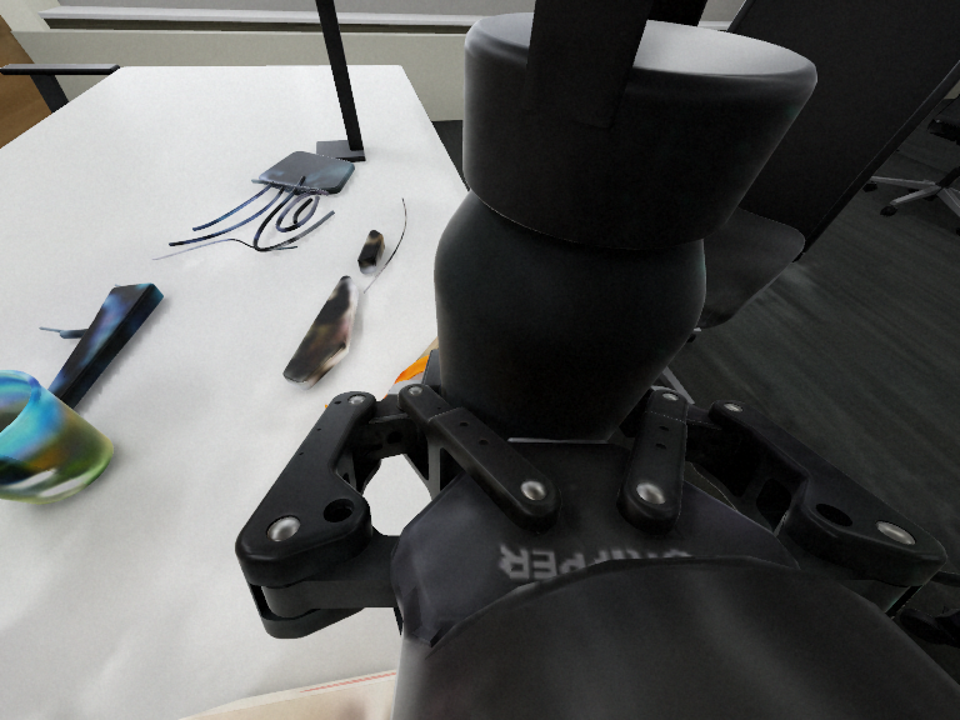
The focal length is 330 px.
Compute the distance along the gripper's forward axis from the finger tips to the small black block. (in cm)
25.8 cm from the fingertips.
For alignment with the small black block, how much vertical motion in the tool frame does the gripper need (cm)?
Estimate: 0.8 cm up.
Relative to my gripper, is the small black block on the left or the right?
Left, no doubt.
